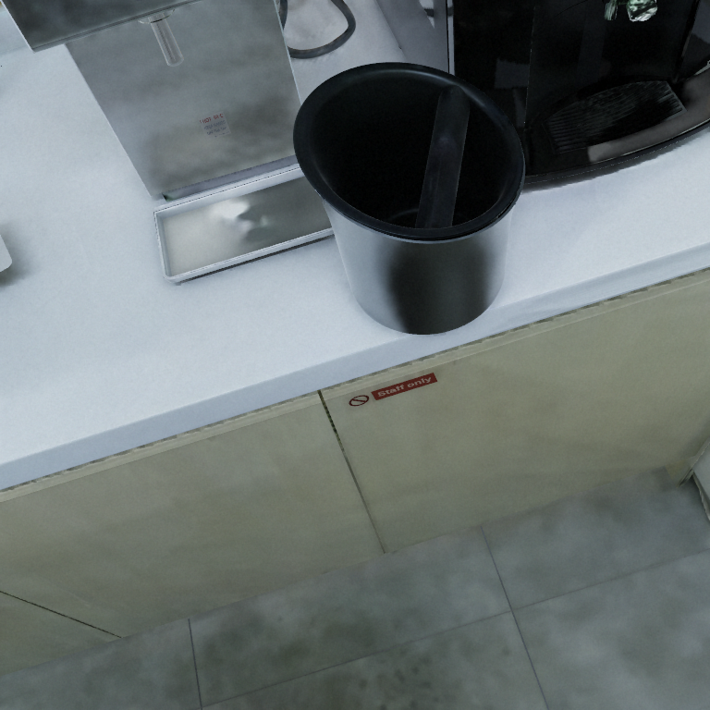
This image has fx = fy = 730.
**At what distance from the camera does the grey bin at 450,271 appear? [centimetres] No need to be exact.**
57

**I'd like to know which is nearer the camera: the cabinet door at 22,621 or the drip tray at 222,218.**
drip tray

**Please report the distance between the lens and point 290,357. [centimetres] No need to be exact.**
66

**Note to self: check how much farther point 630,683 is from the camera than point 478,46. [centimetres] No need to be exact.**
63

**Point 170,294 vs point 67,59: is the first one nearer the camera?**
yes

